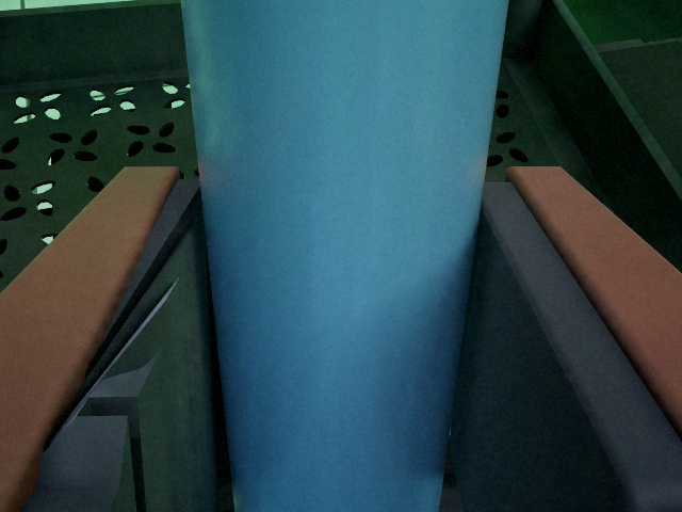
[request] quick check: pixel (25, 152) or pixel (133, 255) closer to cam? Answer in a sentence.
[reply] Between pixel (25, 152) and pixel (133, 255), the one more in the foreground is pixel (133, 255).
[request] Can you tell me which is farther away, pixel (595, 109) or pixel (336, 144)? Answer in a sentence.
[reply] Between pixel (595, 109) and pixel (336, 144), the one lying at greater depth is pixel (595, 109).
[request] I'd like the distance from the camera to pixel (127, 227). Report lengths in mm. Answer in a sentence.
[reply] The z-distance from the camera to pixel (127, 227) is 50mm.
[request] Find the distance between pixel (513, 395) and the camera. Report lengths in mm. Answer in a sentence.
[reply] The distance from the camera to pixel (513, 395) is 47mm.
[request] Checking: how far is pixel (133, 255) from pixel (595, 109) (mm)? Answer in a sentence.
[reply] A straight line from pixel (133, 255) to pixel (595, 109) would be 222mm long.
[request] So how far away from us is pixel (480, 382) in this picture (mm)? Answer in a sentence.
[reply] Pixel (480, 382) has a depth from the camera of 57mm.
